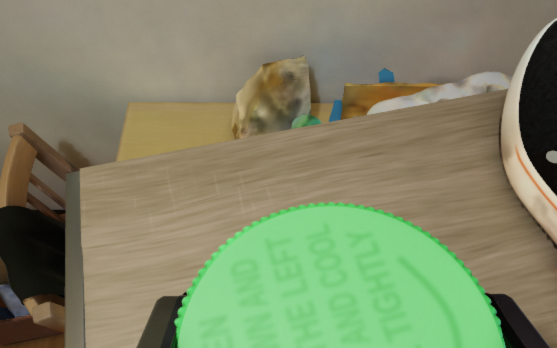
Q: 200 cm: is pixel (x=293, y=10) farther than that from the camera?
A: no
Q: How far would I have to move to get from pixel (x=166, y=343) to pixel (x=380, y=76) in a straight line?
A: That's roughly 94.3 cm.
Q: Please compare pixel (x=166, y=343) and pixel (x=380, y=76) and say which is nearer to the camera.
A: Pixel (x=166, y=343) is the nearer one.
